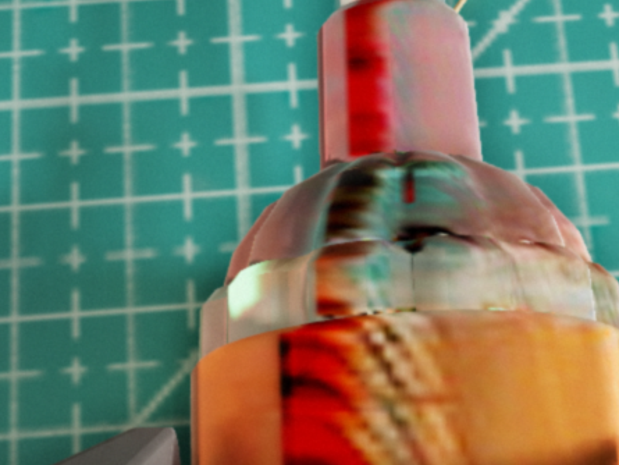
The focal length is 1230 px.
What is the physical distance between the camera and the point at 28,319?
107 millimetres

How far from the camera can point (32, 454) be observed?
0.339 feet

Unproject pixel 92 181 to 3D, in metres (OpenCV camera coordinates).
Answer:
(-0.019, -0.004, 0.110)

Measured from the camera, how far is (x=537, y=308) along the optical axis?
0.248ft

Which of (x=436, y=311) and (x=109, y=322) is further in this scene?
(x=109, y=322)

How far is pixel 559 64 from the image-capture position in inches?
4.40

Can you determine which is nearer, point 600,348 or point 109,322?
point 600,348

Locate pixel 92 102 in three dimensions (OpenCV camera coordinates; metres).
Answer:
(-0.020, -0.012, 0.113)

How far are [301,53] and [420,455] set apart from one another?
53 mm

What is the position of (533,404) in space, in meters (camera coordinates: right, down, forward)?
(0.013, 0.010, 0.072)

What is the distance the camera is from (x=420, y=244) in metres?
0.076

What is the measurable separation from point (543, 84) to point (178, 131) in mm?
33

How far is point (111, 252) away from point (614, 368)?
4.9cm

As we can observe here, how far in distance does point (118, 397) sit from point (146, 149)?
0.022 metres

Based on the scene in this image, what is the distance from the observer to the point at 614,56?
11.2 centimetres

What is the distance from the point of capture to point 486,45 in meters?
0.113

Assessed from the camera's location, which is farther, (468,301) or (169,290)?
(169,290)

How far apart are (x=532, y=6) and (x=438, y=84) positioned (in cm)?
2.9

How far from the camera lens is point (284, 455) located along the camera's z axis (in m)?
0.073

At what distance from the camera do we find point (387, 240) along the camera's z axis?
0.077 metres

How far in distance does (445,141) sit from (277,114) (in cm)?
2.8
